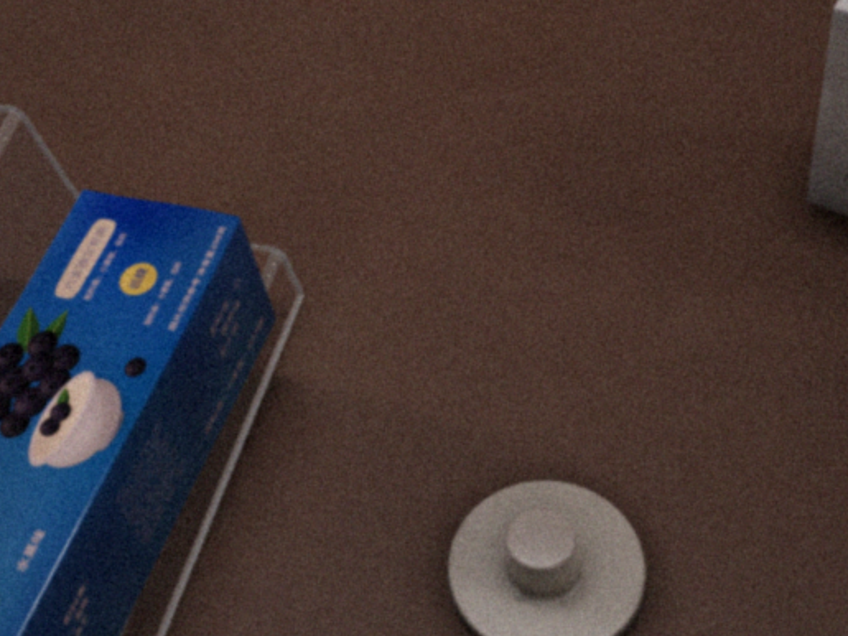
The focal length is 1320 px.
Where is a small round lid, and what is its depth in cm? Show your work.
Position in the image: (577, 582)
Opposite edges: (448, 575), (648, 575)
Size in the image = 648 - 448 = 200 px
Real size ≈ 6.0 cm
Distance = focal length · real size / size in the image = 1320 · 6.0 / 200 = 39.6 cm
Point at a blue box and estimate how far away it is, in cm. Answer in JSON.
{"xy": [132, 412], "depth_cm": 38.4}
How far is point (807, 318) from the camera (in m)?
0.444
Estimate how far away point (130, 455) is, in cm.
38.4
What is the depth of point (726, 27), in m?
0.528
